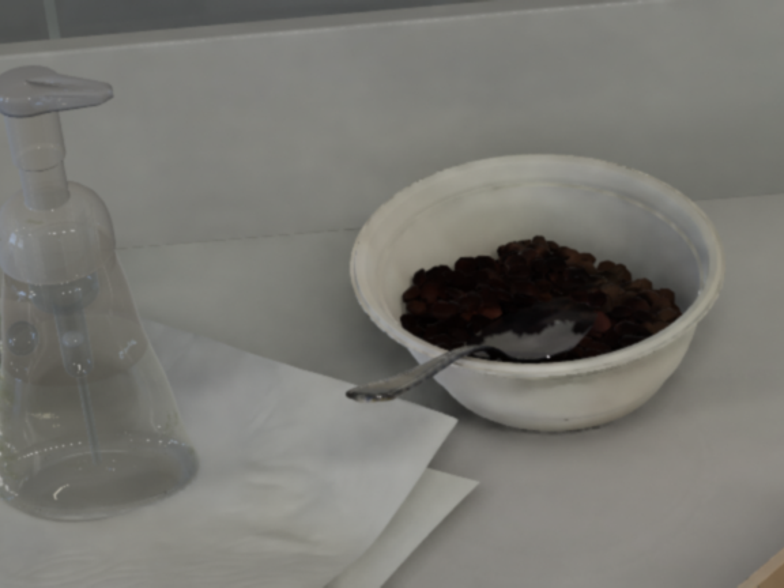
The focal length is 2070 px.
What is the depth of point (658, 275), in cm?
89.0
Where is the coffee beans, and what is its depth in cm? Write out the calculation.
Location: (422, 290)
Edge pixels: (410, 285), (498, 294)
Span in pixels = sqrt((498 - 410)**2 + (294 - 285)**2) = 88 px
Actual span ~ 3.7 cm
Depth = focal length * actual span / span in pixels = 2070 * 3.7 / 88 = 87.0 cm
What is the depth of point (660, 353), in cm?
81.2
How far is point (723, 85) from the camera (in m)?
0.938
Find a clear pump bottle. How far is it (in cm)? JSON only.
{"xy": [95, 388], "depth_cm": 77.8}
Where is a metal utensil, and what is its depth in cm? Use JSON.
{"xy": [557, 320], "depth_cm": 85.5}
